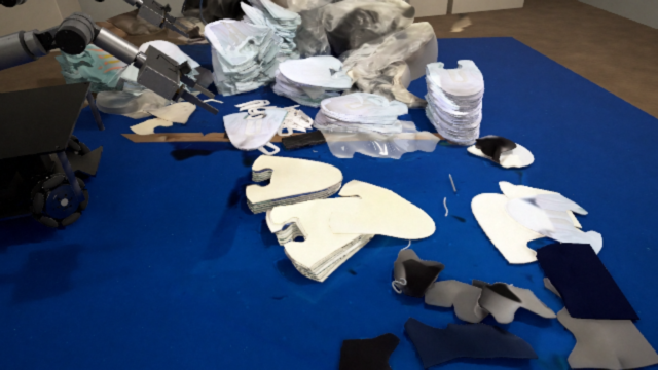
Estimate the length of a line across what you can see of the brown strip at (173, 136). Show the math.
Actual size ≈ 41.3 cm
Edges: (127, 137), (222, 136)
Size in pixels = √((222 - 127)² + (137 - 136)²) = 95 px
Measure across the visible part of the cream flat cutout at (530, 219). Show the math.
Actual size ≈ 34.8 cm
Edges: (480, 226), (588, 213)
Size in pixels = √((588 - 480)² + (226 - 213)²) = 109 px
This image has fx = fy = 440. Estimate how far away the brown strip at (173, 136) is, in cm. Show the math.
Depth = focal length × actual size / size in pixels = 440 × 41.3 / 95 = 191.3 cm
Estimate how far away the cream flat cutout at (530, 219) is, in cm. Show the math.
Depth = focal length × actual size / size in pixels = 440 × 34.8 / 109 = 140.5 cm
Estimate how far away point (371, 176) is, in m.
1.607
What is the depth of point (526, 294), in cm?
111.7
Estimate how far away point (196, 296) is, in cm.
117.9
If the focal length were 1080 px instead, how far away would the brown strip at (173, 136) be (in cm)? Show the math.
Depth = focal length × actual size / size in pixels = 1080 × 41.3 / 95 = 469.5 cm
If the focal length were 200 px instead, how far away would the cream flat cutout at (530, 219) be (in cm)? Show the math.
Depth = focal length × actual size / size in pixels = 200 × 34.8 / 109 = 63.9 cm
